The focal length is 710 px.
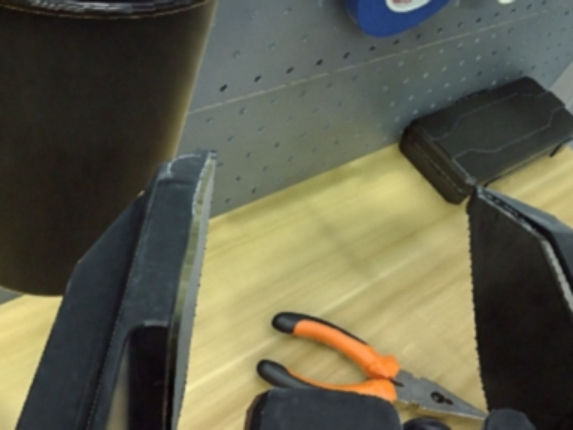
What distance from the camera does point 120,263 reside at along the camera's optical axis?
0.09 meters

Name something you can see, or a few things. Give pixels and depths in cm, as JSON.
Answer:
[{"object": "black tool case", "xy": [528, 129], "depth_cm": 65.8}]

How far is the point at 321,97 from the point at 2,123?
1.097 ft

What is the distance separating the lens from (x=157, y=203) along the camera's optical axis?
0.09 meters

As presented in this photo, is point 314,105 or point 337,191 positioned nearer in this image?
point 314,105

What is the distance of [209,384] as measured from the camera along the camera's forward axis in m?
0.43

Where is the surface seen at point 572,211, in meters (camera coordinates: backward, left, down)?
(-0.667, -0.271, -0.004)

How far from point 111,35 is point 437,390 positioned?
38.4 cm

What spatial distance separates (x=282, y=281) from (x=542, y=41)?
1.230 ft

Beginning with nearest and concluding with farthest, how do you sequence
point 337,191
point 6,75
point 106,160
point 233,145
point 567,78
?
1. point 6,75
2. point 106,160
3. point 233,145
4. point 337,191
5. point 567,78

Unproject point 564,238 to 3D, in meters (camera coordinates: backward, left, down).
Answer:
(-0.099, -0.039, 0.003)

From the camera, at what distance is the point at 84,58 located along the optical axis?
143 millimetres

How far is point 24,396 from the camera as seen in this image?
39.0cm

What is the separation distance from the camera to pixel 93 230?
18.7 centimetres

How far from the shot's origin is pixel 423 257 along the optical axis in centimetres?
56.1

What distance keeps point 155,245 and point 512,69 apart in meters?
0.67

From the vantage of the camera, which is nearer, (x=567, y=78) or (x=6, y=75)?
(x=6, y=75)

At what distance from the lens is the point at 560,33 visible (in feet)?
2.29
